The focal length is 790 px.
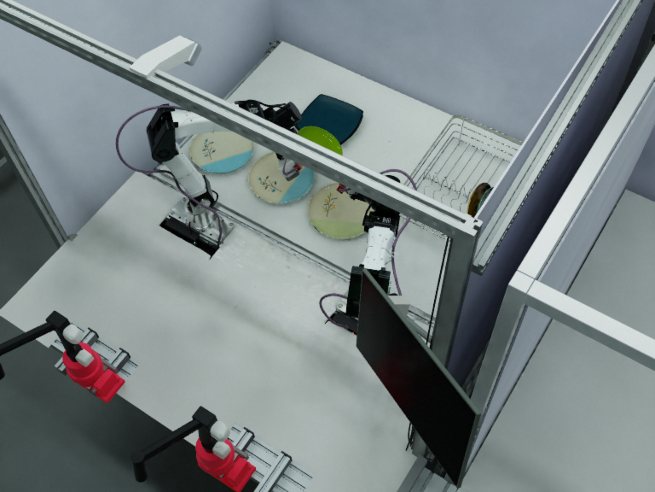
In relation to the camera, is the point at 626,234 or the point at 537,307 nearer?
the point at 537,307

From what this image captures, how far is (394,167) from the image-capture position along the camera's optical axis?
2.516 meters

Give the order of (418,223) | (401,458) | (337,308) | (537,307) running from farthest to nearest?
(418,223) → (337,308) → (401,458) → (537,307)

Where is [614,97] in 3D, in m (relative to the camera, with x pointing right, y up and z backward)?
(0.787, 0.406, -2.157)

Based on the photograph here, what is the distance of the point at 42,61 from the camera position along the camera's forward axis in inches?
77.29

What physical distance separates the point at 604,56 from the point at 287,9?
1530mm

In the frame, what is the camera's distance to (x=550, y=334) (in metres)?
2.180

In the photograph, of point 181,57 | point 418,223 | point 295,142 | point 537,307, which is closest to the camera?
point 537,307

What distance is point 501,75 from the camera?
2391 mm

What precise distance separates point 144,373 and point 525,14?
1.440 m

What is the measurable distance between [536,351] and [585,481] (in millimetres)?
362

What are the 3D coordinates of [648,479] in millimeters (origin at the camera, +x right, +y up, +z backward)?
(798, -580, -1955)

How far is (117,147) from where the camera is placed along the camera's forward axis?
2.043m

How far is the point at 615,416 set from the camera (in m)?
2.046

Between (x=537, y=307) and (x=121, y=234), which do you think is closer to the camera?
(x=537, y=307)

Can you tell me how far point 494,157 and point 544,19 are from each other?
1.662 feet

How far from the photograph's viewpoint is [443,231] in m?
1.172

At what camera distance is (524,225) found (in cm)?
174.5

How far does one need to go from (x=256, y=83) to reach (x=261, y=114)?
0.700 meters

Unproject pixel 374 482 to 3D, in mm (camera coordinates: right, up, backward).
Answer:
(118, -589, -1964)

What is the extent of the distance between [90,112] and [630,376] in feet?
5.407

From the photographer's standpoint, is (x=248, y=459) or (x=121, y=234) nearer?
(x=248, y=459)

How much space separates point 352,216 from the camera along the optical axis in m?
2.405
